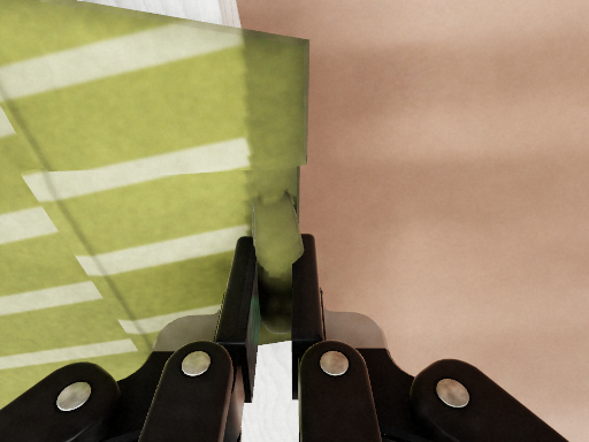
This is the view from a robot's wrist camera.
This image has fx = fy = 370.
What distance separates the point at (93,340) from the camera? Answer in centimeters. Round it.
The depth is 13 centimeters.
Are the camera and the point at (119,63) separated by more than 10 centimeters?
no
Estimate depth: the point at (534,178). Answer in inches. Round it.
Roughly 8 inches from the viewpoint.
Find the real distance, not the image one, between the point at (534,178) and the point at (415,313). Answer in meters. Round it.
Around 0.12 meters.
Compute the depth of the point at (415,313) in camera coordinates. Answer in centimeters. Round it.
Close to 27 centimeters.
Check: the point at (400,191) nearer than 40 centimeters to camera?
yes
